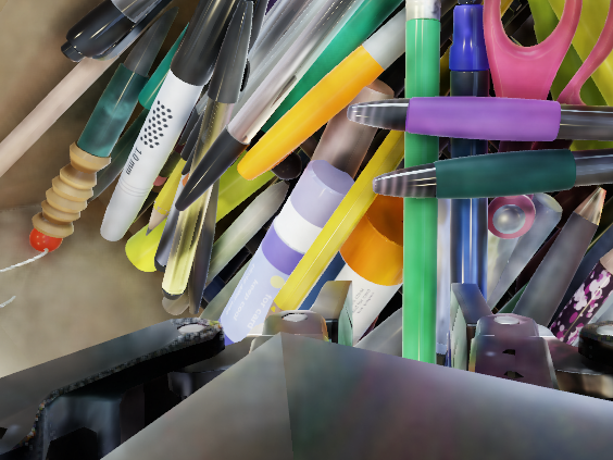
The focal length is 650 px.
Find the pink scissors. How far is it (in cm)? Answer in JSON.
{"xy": [508, 75], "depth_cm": 16.9}
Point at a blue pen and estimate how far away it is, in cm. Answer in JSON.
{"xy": [468, 49], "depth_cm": 16.9}
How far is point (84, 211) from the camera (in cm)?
26.8
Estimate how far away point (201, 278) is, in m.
0.24
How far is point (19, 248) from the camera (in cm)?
23.0
